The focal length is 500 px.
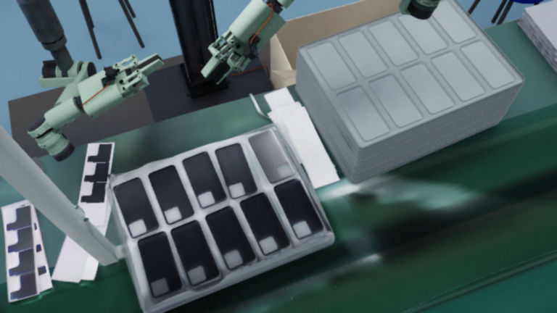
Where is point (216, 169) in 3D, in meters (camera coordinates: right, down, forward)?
(-0.178, 0.039, 1.433)

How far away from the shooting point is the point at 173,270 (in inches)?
50.71

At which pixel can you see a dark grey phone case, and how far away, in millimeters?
(231, 167), 1437 millimeters

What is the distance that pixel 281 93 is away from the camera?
5.336 feet

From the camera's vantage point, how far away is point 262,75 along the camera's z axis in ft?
7.26

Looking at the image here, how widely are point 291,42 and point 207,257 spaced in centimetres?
108.9

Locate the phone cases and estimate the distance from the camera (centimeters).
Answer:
(263,148), 146.5 centimeters

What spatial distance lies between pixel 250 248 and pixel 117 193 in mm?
412

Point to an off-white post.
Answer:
[56, 205]

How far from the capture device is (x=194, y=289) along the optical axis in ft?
4.17

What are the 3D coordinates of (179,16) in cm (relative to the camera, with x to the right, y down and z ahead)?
(-36.4, -51.6, 183.1)

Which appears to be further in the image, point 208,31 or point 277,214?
point 208,31

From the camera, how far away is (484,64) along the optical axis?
143.5cm

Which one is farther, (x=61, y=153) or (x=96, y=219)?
(x=96, y=219)

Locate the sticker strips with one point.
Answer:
[26,284]

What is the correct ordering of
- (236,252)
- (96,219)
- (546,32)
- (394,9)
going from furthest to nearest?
(394,9) > (546,32) > (96,219) > (236,252)

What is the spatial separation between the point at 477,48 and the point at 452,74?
0.13 meters

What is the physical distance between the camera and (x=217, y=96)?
2159 millimetres

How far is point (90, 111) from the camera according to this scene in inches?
45.64

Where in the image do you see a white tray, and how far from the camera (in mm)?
(149,303), 1245 mm

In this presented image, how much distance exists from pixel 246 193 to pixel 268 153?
0.472 ft

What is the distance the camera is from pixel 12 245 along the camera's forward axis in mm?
1374
